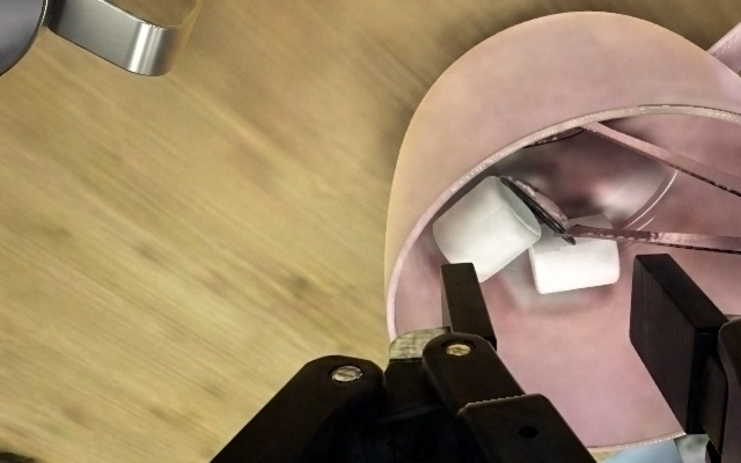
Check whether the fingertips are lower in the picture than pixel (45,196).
Yes.
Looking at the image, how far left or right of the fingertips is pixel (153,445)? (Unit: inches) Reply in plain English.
I need to move sideways to line up with pixel (153,445), and the move is 6.1 inches left.
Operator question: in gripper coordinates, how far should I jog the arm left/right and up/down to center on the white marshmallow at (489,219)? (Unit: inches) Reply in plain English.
Aligning the claw with the white marshmallow at (489,219) in gripper coordinates takes 0.1 inches left and 0.5 inches down.
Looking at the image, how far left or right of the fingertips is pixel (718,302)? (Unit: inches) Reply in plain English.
I need to move sideways to line up with pixel (718,302), and the move is 3.0 inches right.
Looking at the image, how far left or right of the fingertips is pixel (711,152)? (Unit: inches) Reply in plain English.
I need to move sideways to line up with pixel (711,152), and the move is 3.0 inches right.
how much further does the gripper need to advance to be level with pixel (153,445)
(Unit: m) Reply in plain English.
Along the gripper's pointing direction, pixel (153,445) lies ahead of the fingertips by 0.168 meters.
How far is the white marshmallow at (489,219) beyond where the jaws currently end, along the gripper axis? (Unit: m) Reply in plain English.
The along-axis distance from the fingertips to the white marshmallow at (489,219) works out to 0.092 meters.
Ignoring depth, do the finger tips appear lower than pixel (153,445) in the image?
No.
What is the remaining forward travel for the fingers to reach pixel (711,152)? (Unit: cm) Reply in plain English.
The forward offset of pixel (711,152) from the gripper's fingertips along the gripper's pointing direction is 10.8 centimeters.
